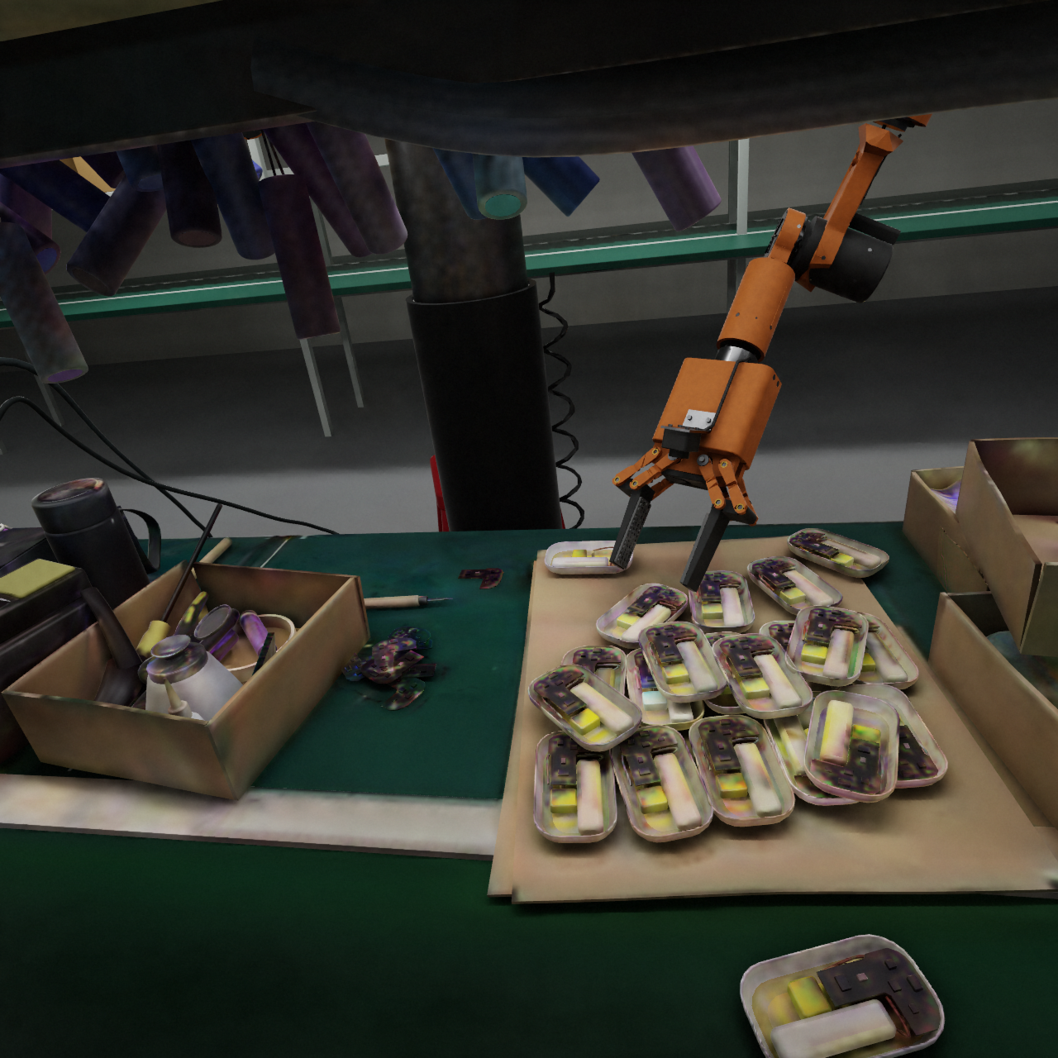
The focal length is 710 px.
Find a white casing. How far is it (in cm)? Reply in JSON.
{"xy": [779, 999], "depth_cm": 34.7}
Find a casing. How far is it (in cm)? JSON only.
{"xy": [631, 621], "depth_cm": 60.6}
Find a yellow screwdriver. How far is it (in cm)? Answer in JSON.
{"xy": [155, 636], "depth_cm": 63.1}
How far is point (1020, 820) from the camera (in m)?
0.410
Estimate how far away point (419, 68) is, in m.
0.216
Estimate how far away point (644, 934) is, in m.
0.386
